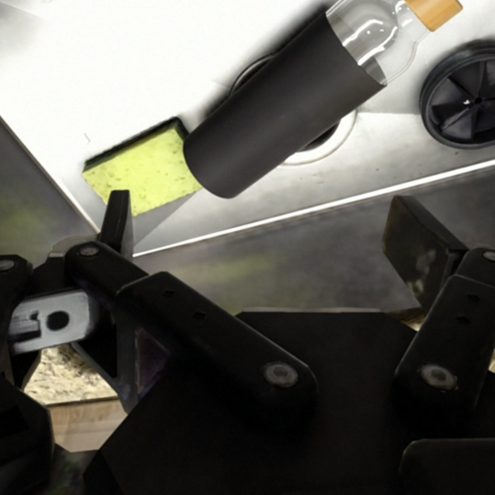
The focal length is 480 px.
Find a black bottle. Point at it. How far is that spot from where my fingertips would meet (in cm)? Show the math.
Where the fingertips would meet: at (255, 200), depth ≈ 17.5 cm
Black bottle: at (366, 22), depth ≈ 31.6 cm
Ahead = object depth - fingertip depth = 31.6 - 17.5 = 14.1 cm
Right of the fingertips ≈ 9.0 cm
Down from the fingertips ≈ -11.5 cm
Distance = √(ahead² + right² + down²) = √(14.1² + 9.0² + (-11.5)²) = 20.3 cm
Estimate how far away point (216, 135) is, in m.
0.394
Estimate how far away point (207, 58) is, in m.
0.415
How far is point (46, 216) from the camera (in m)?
0.498
